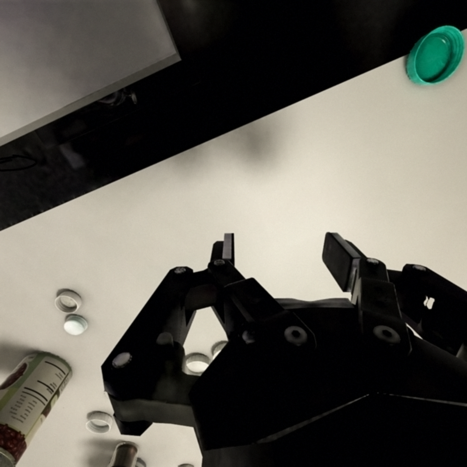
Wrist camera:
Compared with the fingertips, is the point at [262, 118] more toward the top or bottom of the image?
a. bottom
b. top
b. top
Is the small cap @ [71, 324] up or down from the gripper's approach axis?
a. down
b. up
a. down
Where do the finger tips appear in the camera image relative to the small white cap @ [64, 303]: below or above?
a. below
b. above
b. above
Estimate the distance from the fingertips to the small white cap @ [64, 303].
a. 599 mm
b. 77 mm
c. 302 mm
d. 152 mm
c. 302 mm
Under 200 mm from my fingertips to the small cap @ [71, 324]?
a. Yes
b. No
b. No
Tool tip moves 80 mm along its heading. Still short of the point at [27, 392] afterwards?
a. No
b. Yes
a. No
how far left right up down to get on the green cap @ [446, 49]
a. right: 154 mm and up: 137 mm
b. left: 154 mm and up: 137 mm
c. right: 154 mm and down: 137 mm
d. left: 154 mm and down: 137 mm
a. right: 154 mm and up: 137 mm
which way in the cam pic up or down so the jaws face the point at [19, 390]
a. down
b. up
a. down
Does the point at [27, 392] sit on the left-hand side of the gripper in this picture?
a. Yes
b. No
a. Yes
